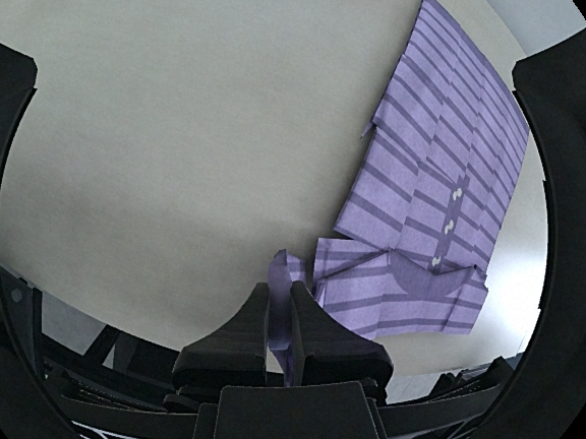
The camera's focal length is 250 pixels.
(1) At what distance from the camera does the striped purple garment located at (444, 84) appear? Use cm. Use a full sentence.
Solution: The striped purple garment located at (444, 84) appears at a camera distance of 19.8cm.
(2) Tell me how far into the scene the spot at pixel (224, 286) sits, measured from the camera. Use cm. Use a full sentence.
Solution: Measured from the camera, the spot at pixel (224, 286) is 16.2cm away.
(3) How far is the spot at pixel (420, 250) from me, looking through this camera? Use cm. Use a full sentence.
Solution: The spot at pixel (420, 250) appears at a camera distance of 20.5cm.
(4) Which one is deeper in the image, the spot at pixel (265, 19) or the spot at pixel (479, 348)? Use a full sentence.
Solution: In this photo, of the spot at pixel (479, 348) and the spot at pixel (265, 19), the more distant one is the spot at pixel (479, 348).
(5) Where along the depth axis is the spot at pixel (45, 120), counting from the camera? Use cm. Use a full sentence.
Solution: In this image, the depth of the spot at pixel (45, 120) is roughly 10.6cm.
